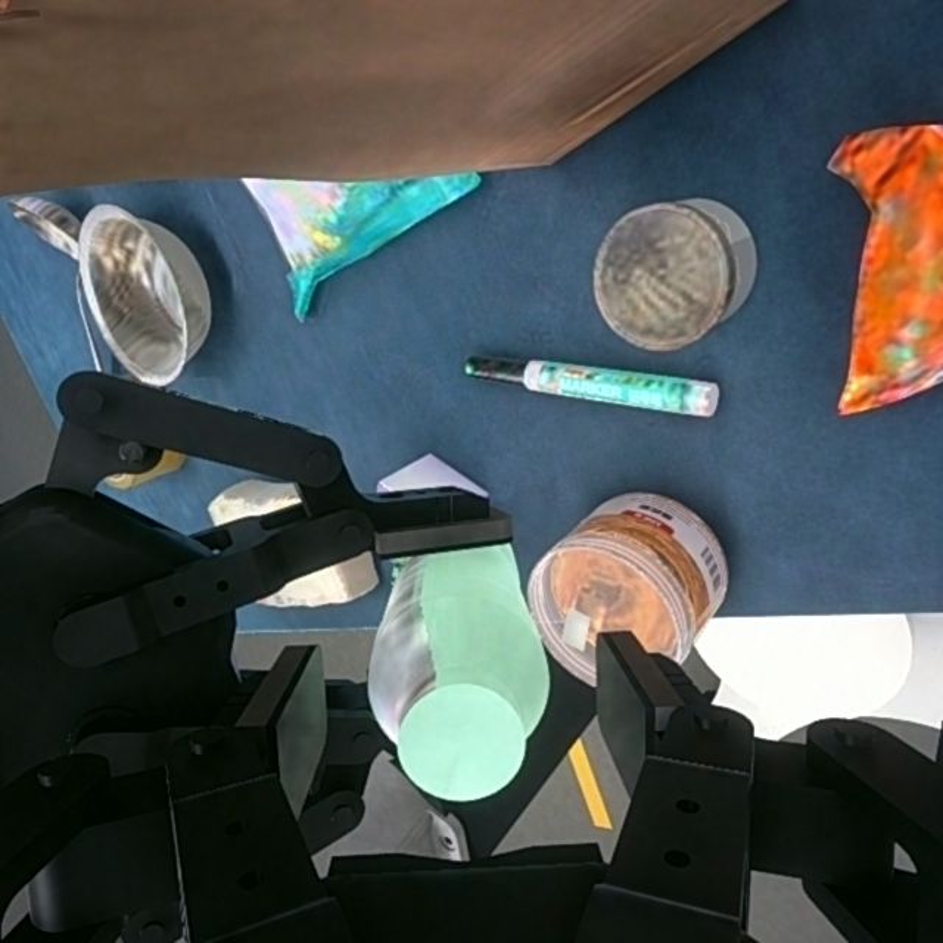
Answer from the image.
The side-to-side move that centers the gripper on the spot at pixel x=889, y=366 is 16.0cm to the right.
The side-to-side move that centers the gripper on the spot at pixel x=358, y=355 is 6.3cm to the left.
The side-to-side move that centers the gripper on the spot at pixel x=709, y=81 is 10.4cm to the right.
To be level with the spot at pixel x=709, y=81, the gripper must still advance 16.7cm.
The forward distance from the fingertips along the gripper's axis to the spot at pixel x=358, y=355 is 34.1cm.
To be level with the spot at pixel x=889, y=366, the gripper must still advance 12.0cm.
